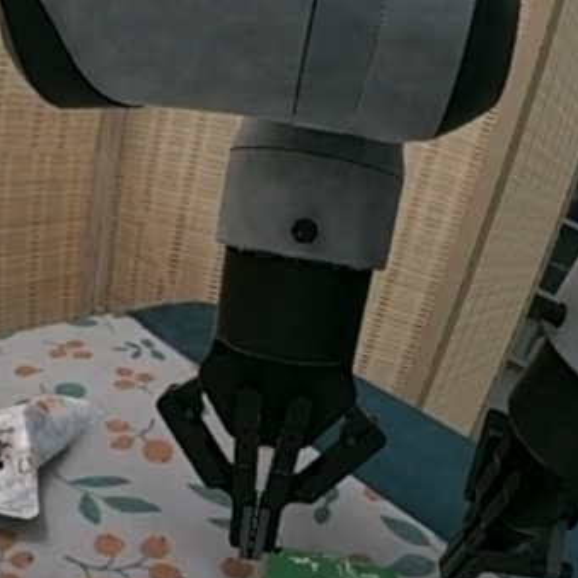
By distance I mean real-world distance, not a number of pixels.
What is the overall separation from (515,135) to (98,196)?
0.61 m

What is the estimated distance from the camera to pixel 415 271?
0.88m

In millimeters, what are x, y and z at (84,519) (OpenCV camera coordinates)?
(-147, 155, 356)

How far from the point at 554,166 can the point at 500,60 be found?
0.98 metres

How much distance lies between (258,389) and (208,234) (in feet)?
2.13

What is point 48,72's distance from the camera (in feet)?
0.56

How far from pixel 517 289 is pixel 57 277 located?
2.920ft

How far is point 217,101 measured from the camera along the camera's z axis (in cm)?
18.5

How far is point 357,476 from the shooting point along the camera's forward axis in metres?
0.49

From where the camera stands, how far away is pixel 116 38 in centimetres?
16.0

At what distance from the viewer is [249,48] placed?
161 mm

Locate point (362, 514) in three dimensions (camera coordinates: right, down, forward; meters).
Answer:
(0.060, 0.183, 0.434)

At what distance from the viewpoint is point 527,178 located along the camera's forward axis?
0.92 meters

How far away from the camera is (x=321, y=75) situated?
0.17 meters

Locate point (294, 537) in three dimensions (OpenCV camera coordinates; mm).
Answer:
(3, 183, 388)

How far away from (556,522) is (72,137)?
70.2 cm

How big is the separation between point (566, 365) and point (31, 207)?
664 millimetres

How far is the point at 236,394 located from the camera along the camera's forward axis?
0.29 meters
